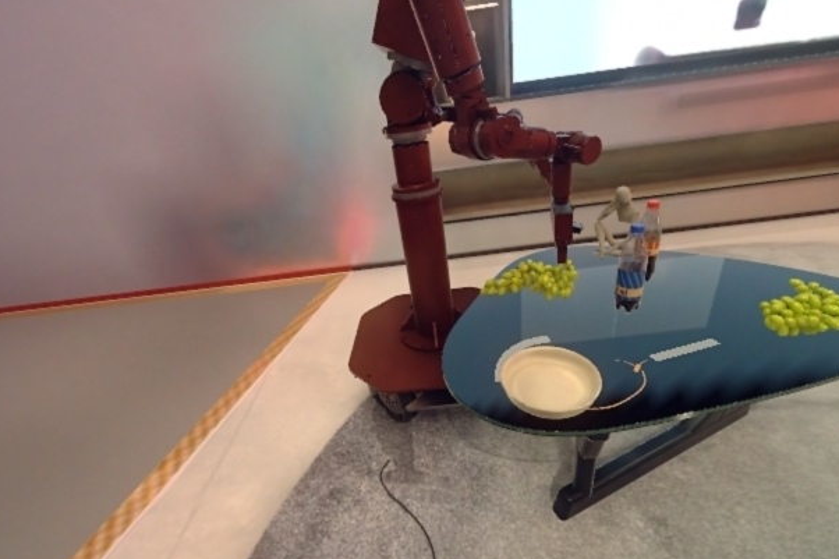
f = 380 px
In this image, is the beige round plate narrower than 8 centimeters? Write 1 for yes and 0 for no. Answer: 0
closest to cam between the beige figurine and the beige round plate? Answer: the beige round plate
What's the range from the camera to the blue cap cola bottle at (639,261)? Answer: about 92.0 centimeters
